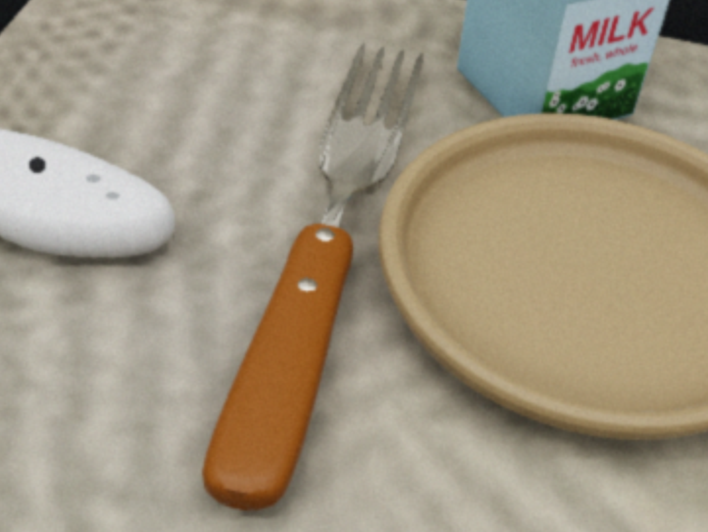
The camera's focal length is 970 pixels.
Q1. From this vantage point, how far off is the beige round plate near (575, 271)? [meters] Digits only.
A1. 0.273

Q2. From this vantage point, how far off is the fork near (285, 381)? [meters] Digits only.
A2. 0.233

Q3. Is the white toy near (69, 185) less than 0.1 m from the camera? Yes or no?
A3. no

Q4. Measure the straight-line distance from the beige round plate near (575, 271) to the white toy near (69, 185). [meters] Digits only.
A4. 0.142

